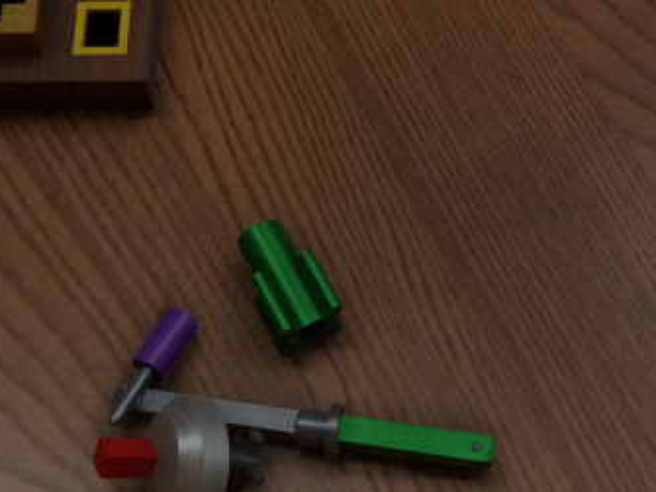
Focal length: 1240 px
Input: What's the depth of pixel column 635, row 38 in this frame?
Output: It's 0.537 m away.
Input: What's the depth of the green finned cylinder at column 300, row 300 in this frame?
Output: It's 0.457 m away.
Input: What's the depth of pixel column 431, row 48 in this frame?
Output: It's 0.535 m away.
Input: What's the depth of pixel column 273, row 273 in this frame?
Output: It's 0.463 m away.
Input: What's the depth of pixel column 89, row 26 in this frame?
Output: It's 0.515 m away.
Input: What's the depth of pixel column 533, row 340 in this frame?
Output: It's 0.475 m away.
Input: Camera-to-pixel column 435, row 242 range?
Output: Roughly 0.494 m from the viewpoint.
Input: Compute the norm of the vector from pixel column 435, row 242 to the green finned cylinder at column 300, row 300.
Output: My estimate is 0.067 m.
